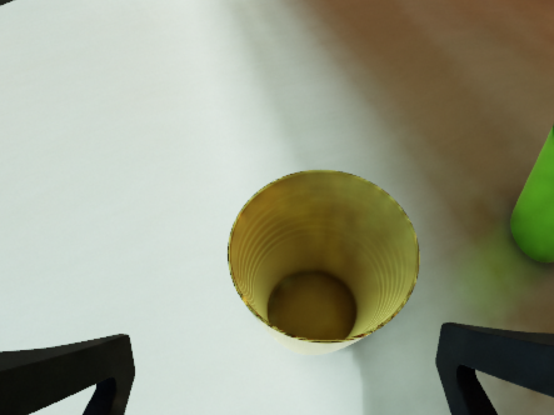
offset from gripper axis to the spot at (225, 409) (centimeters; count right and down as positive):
-3.0, 8.7
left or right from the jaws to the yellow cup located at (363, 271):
right
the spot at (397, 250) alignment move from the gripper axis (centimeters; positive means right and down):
5.1, -0.7
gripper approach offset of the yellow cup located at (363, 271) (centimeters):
10.4
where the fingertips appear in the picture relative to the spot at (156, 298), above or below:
below
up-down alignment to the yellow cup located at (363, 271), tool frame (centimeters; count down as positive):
1.6
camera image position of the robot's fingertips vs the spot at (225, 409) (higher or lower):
higher
